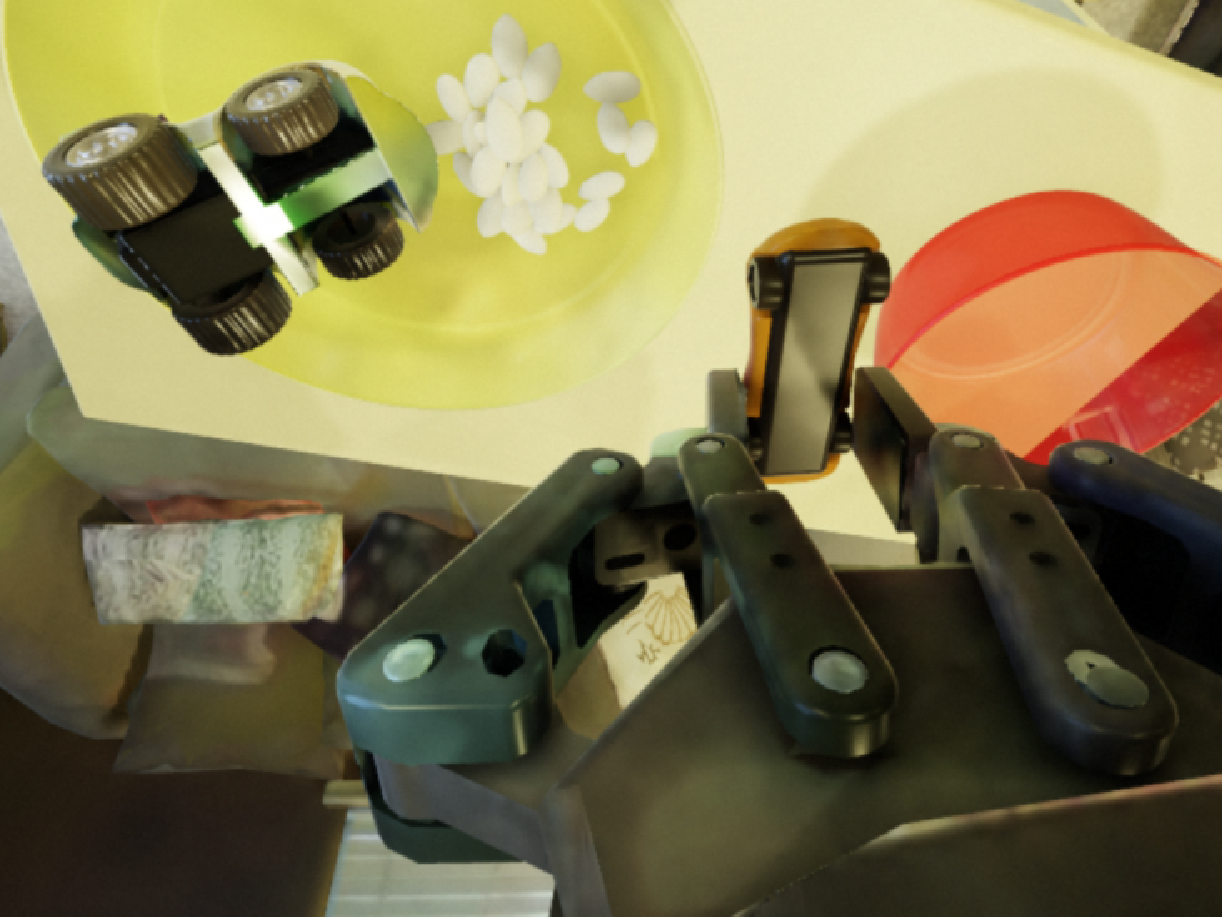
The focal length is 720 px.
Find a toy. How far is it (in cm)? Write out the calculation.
Position in the image: (247, 160)
Opposite edges: (106, 269), (406, 108)
Apparent size = √((406 - 106)² + (269 - 108)²) = 340 px
True size ≈ 8.9 cm
Distance from the camera = focal length · true size / apparent size = 720 · 8.9 / 340 = 18.8 cm
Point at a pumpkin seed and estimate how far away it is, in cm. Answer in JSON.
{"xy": [497, 112], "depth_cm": 20.2}
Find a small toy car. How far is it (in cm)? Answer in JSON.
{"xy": [804, 399], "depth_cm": 16.0}
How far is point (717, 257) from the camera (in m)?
0.252
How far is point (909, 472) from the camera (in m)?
0.136
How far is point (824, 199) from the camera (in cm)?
23.6
